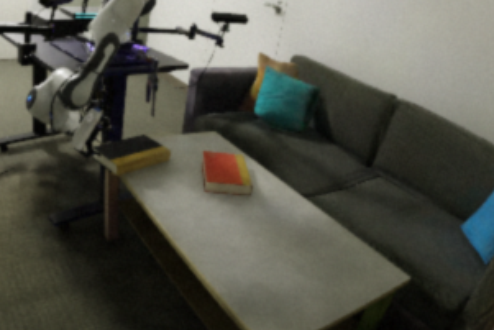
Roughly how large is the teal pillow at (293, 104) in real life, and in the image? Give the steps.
Physical size ≈ 30.3 cm
Edge pixels: (259, 93), (314, 111)
Size in pixels = √((314 - 259)² + (111 - 93)²) = 58 px
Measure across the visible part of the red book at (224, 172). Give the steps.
Physical size ≈ 16.7 cm
Edge pixels: (202, 171), (249, 175)
Size in pixels = √((249 - 202)² + (175 - 171)²) = 47 px
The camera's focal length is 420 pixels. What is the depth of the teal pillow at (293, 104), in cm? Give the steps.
Depth = focal length × physical size / size in pixels = 420 × 30.3 / 58 = 219.4 cm
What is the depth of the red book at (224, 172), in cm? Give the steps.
Depth = focal length × physical size / size in pixels = 420 × 16.7 / 47 = 149.2 cm
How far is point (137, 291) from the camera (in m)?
1.535
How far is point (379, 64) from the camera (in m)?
2.167
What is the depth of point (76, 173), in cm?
221.9
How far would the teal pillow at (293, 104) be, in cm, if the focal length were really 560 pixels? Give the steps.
Depth = focal length × physical size / size in pixels = 560 × 30.3 / 58 = 292.6 cm
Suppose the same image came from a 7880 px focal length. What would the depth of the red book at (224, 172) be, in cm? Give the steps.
Depth = focal length × physical size / size in pixels = 7880 × 16.7 / 47 = 2799.9 cm
